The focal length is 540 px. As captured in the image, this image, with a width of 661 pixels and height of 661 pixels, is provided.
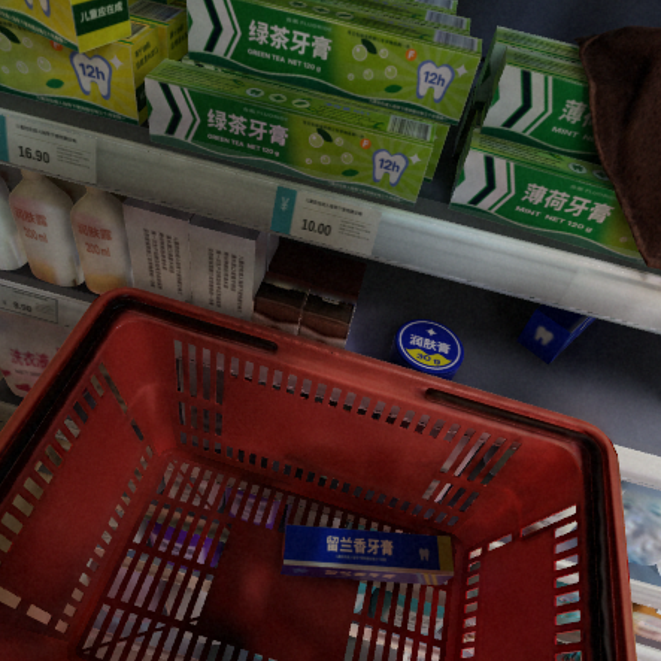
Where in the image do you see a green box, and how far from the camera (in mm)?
[537, 87], 317 mm

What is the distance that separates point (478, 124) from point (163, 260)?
11.32 inches

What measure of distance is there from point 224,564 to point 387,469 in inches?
8.25

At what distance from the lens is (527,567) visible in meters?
0.51

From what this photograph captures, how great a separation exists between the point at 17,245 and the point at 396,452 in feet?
1.41

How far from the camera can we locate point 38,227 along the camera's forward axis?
47.9cm

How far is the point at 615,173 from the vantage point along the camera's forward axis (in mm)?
323

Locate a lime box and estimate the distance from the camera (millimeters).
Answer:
(320, 49), 332 millimeters

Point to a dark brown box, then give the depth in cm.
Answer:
(278, 294), 49.9 cm

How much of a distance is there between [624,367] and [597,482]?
17.2 centimetres

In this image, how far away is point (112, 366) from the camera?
50.5cm

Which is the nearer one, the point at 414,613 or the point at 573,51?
the point at 573,51

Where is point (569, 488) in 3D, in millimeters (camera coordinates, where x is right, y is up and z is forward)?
(213, -141, 488)

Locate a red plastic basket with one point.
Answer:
[288, 605]

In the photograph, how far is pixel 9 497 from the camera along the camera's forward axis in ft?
1.32

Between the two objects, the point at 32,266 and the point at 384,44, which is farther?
the point at 32,266

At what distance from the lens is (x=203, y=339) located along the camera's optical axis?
1.637ft

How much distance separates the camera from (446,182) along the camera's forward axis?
386 millimetres

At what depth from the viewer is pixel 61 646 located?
52.5cm

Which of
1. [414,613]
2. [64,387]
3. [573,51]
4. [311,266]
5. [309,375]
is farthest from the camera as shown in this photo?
[414,613]

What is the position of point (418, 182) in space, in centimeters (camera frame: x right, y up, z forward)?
(5.6, 9.5, 34.4)
